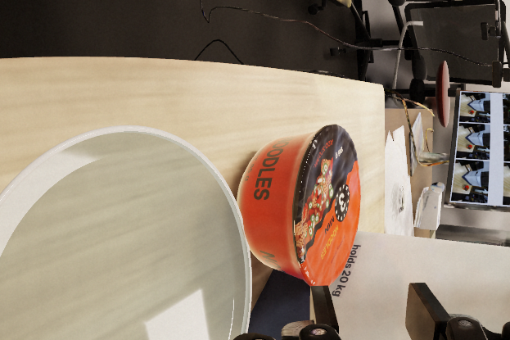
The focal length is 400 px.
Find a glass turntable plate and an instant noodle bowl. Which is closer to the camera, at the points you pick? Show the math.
Glass turntable plate: at (69, 319), depth ≈ 18.5 cm
Instant noodle bowl: at (284, 221), depth ≈ 29.3 cm
Comparison: 18.5 < 29.3
Closer to the camera: glass turntable plate
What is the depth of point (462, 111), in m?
1.400
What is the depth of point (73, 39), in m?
0.898
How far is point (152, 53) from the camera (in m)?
1.173
